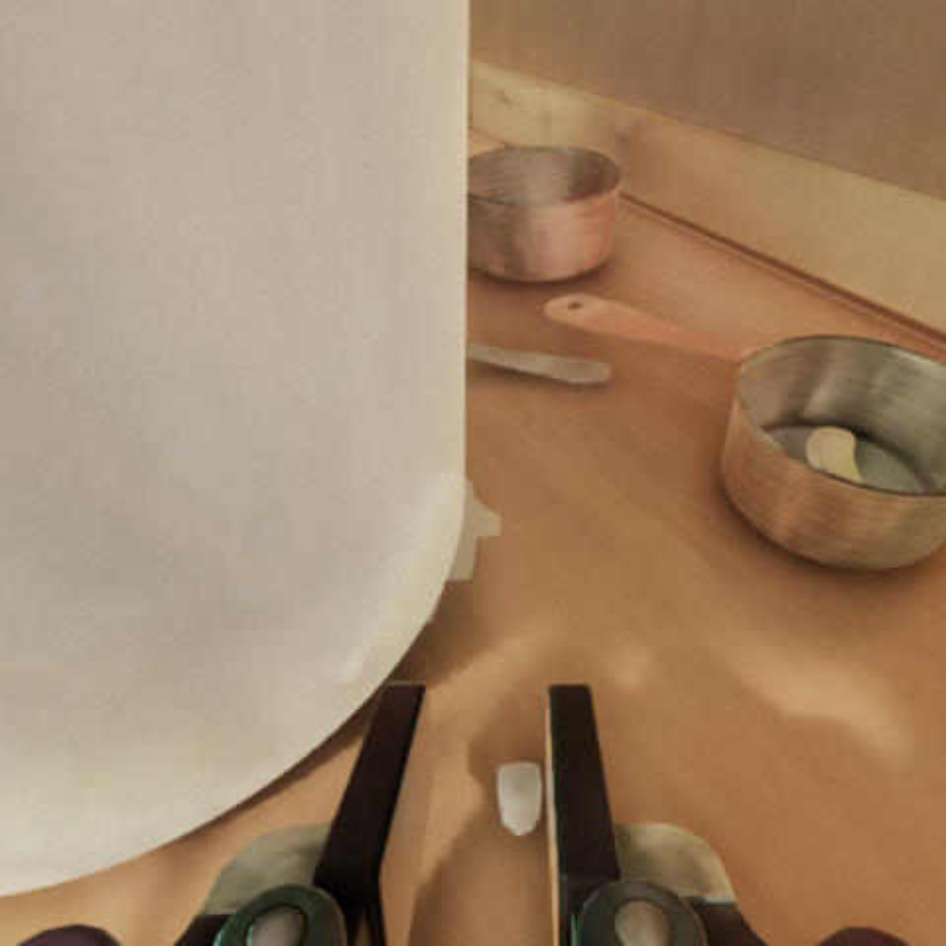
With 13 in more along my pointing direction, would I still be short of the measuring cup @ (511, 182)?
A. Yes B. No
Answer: B.
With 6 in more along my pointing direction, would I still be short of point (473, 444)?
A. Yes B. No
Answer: B.
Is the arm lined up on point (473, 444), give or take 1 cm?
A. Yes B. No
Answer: B.
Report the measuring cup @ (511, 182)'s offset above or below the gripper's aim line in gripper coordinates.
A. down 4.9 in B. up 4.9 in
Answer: B.
